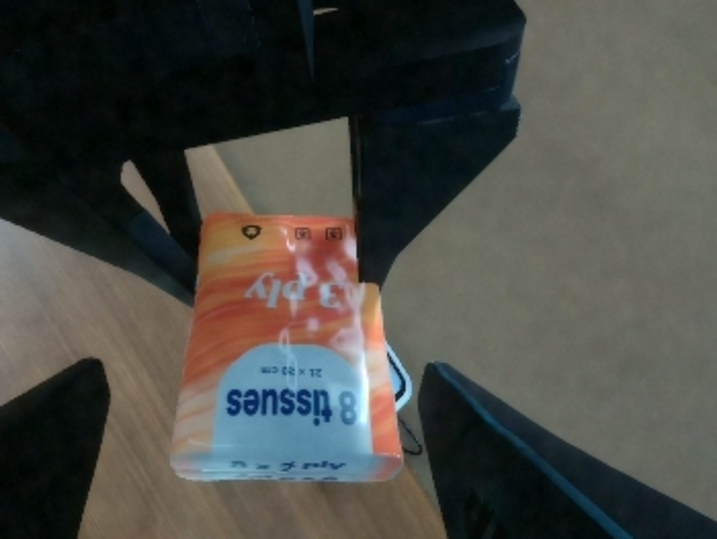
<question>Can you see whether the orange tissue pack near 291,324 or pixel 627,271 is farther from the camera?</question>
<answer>In terms of distance to the camera, between the orange tissue pack near 291,324 and pixel 627,271 the larger belongs to pixel 627,271.</answer>
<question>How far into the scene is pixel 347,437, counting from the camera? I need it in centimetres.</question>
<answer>The distance between the lens and pixel 347,437 is 9.0 cm.</answer>
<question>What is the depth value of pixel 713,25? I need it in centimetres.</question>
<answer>In camera coordinates, pixel 713,25 has a depth of 32.8 cm.</answer>
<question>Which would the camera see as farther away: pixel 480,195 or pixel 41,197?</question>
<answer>Of pixel 480,195 and pixel 41,197, the one with the larger depth is pixel 480,195.</answer>
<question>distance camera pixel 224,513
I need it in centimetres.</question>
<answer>In this image, the depth of pixel 224,513 is roughly 31.5 cm.</answer>
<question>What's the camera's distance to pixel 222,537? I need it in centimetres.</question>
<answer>From the viewpoint of this photo, pixel 222,537 is 30.5 cm away.</answer>
